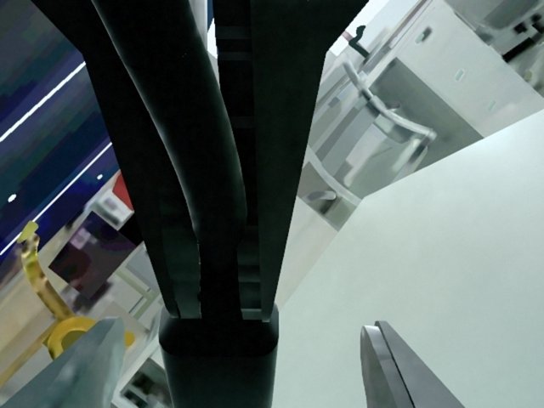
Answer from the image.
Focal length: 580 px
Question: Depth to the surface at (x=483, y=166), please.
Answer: Estimated at 53.9cm.

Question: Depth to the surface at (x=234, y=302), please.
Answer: Estimated at 6.1cm.

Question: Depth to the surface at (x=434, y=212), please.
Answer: Estimated at 55.7cm.

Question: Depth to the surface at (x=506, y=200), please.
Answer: Estimated at 44.4cm.

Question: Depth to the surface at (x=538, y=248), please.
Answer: Estimated at 35.5cm.

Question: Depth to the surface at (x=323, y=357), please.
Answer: Estimated at 52.4cm.

